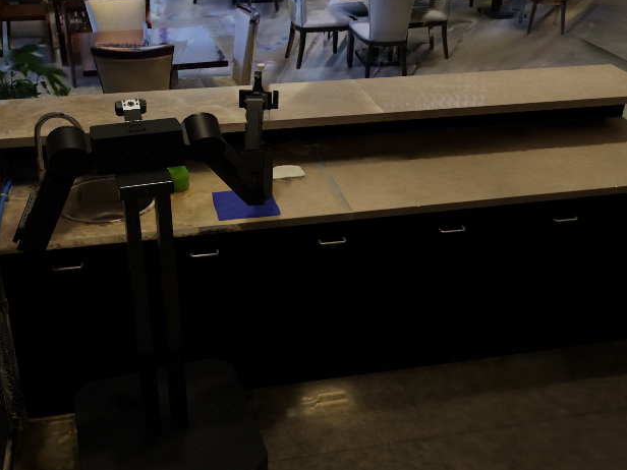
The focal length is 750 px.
The estimated distance from the chrome tap spout at pixel column 38, row 136 to the cupboard door at pixel column 545, row 245 is 2.06 m.
Relative to the camera, the point at column 341, row 276 sits at a depth of 2.95 m.
The distance between the camera and the cupboard door at pixel column 545, row 245 comes out to 3.12 m.
The 3D distance between the point at column 112, row 433 and the blue water pipe at pixel column 3, row 200 comes to 0.96 m.
Seen from the camera, the chrome tap spout at pixel column 38, row 136 lies at a depth of 2.76 m.
